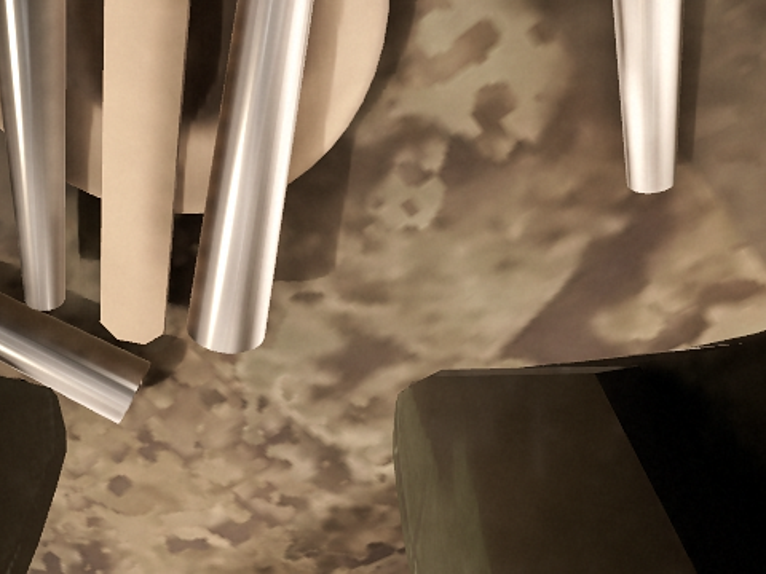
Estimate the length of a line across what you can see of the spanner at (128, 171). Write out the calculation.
Actual size ~ 1.9 cm
Edge pixels: (102, 171), (176, 172)
Size in pixels = sqrt((176 - 102)**2 + (172 - 171)**2) = 74 px
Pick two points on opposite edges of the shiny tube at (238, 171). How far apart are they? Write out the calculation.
Actual size ~ 1.7 cm
Edge pixels: (211, 168), (287, 179)
Size in pixels = sqrt((287 - 211)**2 + (179 - 168)**2) = 77 px
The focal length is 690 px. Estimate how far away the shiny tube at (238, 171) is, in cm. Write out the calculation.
Depth = focal length * actual size / size in pixels = 690 * 1.7 / 77 = 15.2 cm
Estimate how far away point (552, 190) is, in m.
0.176
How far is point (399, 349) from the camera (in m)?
0.208
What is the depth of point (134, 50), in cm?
15.4
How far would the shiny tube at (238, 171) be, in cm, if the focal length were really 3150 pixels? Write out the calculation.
Depth = focal length * actual size / size in pixels = 3150 * 1.7 / 77 = 69.5 cm
